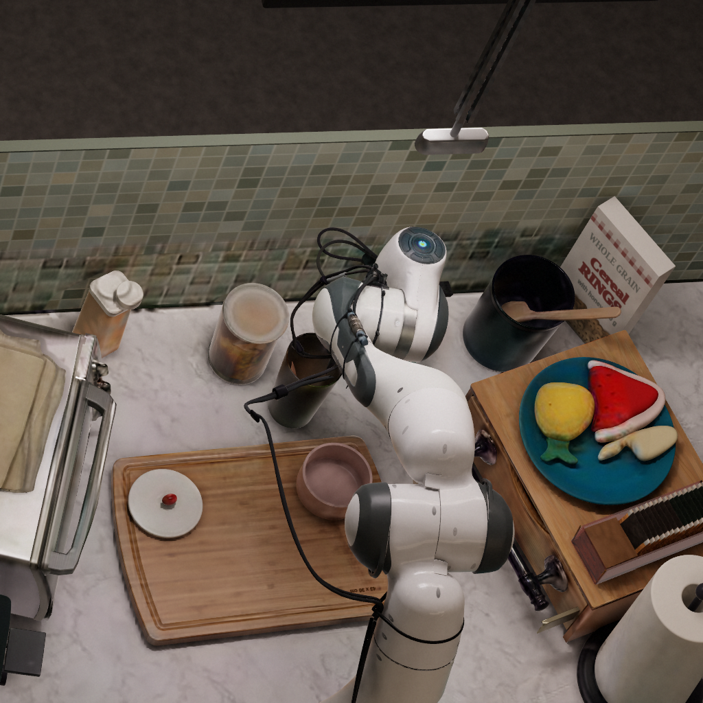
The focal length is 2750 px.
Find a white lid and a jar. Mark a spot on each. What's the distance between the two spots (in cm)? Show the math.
White lid: pixel (173, 508), depth ≈ 411.6 cm
Jar: pixel (242, 364), depth ≈ 422.7 cm
Difference in the image plane ≈ 23.7 cm
Depth difference = 422.7 - 411.6 = 11.1 cm
Straight-line distance = √(difference in the image plane² + depth difference²) = √(23.7² + 11.1²) = 26.2 cm
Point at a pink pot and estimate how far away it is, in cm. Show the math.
Position in the image: (327, 494)
Opposite edges: (308, 510), (354, 449)
Size in pixels = √((354 - 308)² + (510 - 449)²) = 76 px
Real size ≈ 11.8 cm
Distance from the camera = focal length · real size / size in pixels = 2750 · 11.8 / 76 = 427.0 cm
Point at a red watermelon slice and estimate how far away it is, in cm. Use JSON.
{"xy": [630, 405], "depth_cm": 423.6}
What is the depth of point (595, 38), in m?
5.913
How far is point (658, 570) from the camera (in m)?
3.964
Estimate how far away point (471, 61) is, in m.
5.799
